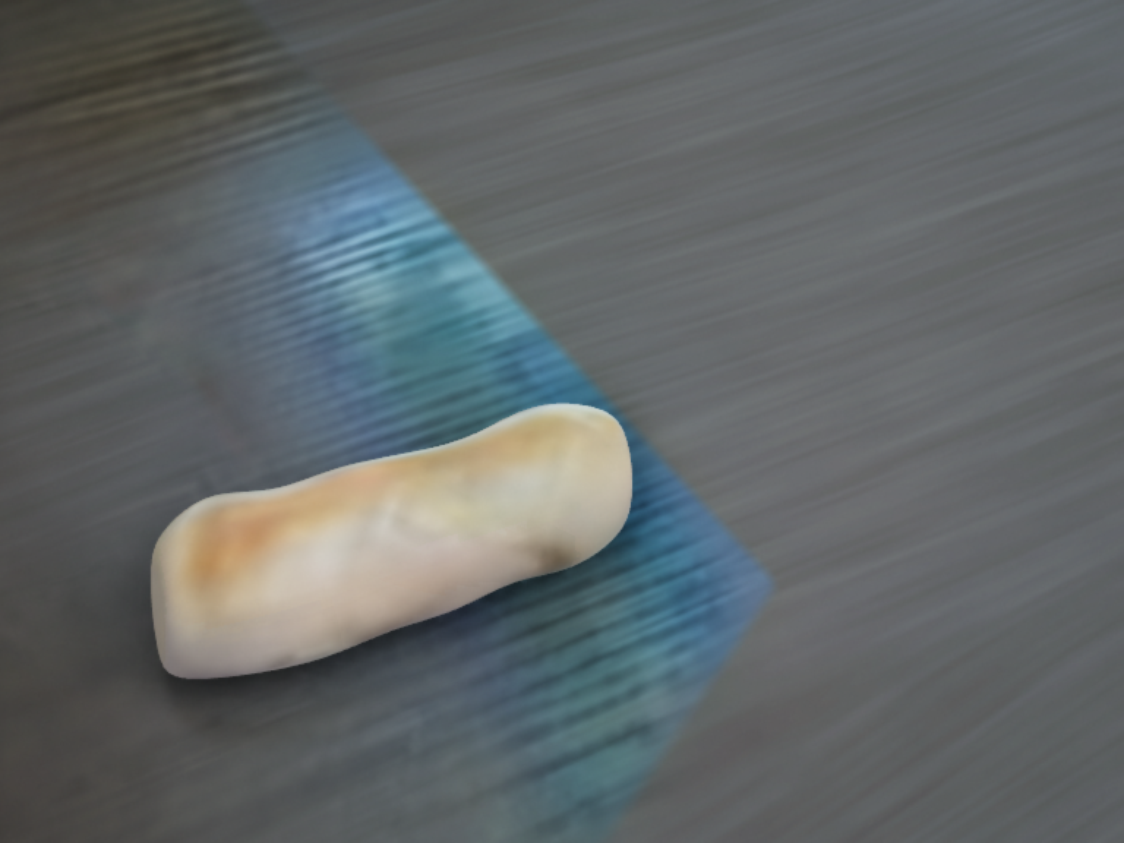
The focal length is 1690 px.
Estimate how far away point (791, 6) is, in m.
0.438
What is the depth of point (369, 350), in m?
0.358
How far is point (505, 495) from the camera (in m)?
0.306
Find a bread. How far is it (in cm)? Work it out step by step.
Pixel: (327, 571)
Edge pixels: (152, 609), (632, 476)
Apparent size = √((632 − 152)² + (609 − 476)²) = 498 px
True size ≈ 8.8 cm
Distance = focal length × true size / apparent size = 1690 × 8.8 / 498 = 29.9 cm
